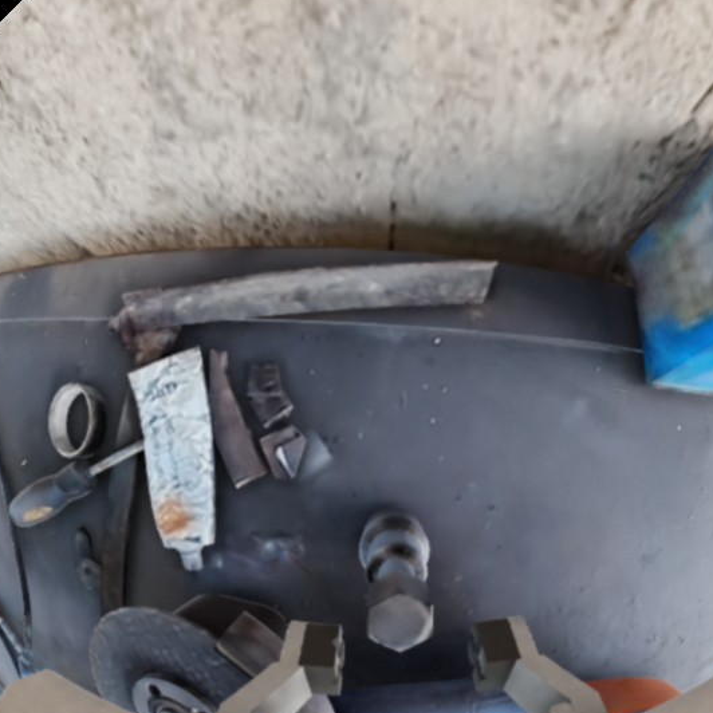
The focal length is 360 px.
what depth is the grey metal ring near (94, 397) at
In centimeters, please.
The camera is 20.6 centimeters from the grey metal ring near (94, 397).
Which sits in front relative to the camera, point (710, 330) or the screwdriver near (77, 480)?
Point (710, 330) is closer to the camera.
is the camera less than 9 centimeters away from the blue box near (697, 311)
no
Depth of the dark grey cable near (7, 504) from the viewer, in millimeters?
191 millimeters or so.
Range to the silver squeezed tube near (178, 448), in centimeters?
The depth is 18.6 centimeters.
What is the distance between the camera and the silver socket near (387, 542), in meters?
I'd say 0.126 meters.
